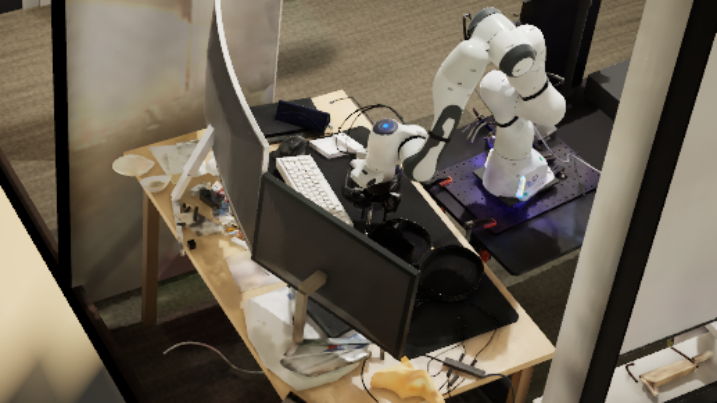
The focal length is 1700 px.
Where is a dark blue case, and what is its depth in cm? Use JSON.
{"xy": [303, 119], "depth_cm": 522.2}
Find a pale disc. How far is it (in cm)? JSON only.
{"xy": [128, 164], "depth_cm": 509.4}
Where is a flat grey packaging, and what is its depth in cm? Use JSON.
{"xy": [314, 371], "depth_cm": 449.7}
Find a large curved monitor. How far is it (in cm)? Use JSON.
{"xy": [233, 153], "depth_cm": 463.3}
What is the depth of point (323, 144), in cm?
519.2
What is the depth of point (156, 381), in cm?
545.8
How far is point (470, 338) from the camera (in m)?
4.665
